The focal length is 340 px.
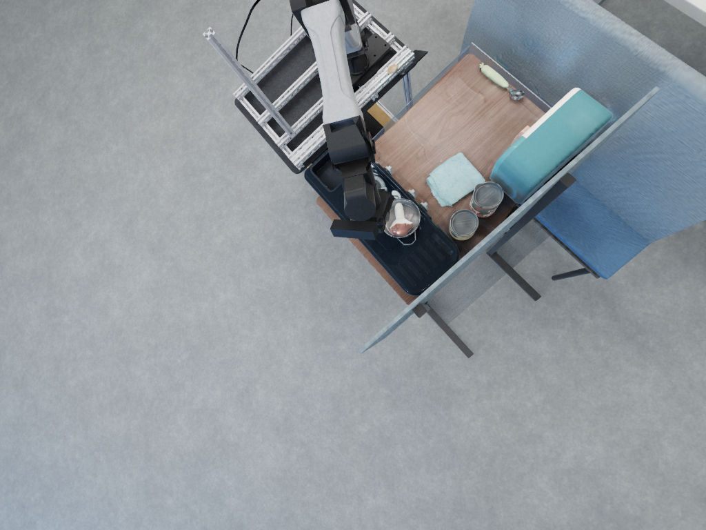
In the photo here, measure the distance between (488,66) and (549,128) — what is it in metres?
0.31

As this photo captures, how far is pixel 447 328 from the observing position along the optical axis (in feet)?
4.89

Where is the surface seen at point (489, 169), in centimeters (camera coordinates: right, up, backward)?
(35.3, 24.6, -87.6)

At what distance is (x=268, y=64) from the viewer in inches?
41.87

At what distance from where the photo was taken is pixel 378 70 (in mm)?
976

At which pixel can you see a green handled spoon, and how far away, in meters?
(500,81), 0.881 meters

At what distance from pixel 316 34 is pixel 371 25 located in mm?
600

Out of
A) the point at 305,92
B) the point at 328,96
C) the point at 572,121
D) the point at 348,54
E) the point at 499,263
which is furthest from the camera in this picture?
the point at 499,263

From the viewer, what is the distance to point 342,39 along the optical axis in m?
0.57

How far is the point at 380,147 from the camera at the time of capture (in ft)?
3.12

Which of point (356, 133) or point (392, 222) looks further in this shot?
point (392, 222)

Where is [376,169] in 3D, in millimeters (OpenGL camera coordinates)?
(63, 253, -899)

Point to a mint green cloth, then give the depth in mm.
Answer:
[447,183], 887 mm

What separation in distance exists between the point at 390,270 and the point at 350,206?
0.983 ft

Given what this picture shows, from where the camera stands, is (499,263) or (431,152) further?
(499,263)

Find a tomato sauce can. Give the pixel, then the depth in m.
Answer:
(482, 205), 0.795 m

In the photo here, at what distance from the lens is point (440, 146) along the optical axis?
0.91 meters

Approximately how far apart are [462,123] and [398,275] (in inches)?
17.53

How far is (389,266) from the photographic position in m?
0.86

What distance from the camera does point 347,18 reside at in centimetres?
60.0
